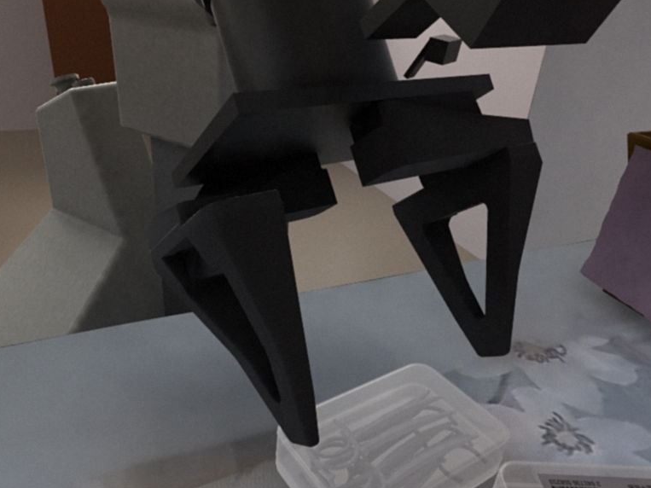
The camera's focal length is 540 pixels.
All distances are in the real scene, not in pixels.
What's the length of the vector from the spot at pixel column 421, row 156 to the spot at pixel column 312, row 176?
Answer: About 47mm apart.
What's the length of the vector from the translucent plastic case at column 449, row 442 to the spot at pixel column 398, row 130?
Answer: About 116mm apart.
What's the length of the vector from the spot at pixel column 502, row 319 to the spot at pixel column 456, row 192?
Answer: About 52mm apart.
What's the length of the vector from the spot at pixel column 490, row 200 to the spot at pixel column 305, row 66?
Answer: About 85mm apart.
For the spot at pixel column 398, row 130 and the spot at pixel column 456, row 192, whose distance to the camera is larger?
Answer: The spot at pixel column 456, row 192 is farther.
